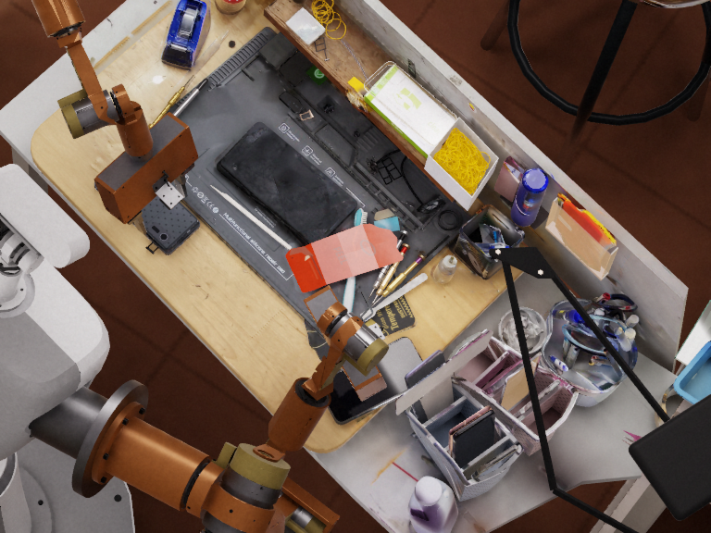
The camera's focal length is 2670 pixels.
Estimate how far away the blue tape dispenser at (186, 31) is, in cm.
430.6
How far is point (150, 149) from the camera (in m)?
3.897
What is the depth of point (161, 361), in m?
4.866
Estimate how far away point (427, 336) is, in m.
4.091
